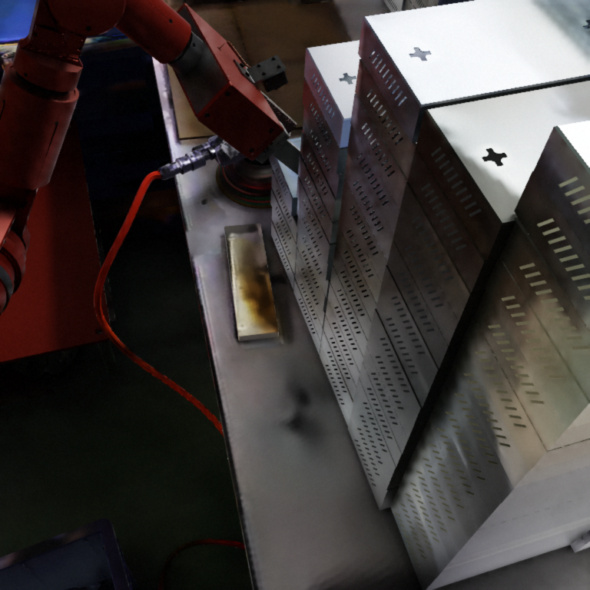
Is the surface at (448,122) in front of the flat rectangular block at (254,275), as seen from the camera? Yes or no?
yes
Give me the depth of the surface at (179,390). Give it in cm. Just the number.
100.4
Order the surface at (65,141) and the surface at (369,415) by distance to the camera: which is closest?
surface at (369,415)
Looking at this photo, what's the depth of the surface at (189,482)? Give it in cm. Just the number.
126.7
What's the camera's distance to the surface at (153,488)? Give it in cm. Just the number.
125.6
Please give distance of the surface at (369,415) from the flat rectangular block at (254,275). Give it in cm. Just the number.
26.7
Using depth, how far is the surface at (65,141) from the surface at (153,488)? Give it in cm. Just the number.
71.8
